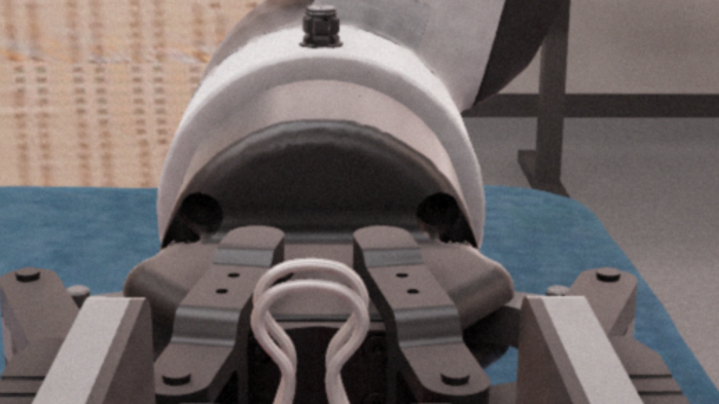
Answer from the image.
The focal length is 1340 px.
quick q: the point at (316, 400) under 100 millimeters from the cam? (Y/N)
N
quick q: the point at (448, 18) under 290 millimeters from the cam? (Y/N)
N
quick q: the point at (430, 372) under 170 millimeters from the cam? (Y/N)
N
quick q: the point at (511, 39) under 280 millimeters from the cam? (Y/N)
N
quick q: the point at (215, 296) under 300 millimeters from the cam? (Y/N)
Y
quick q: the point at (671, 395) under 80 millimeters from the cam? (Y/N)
N
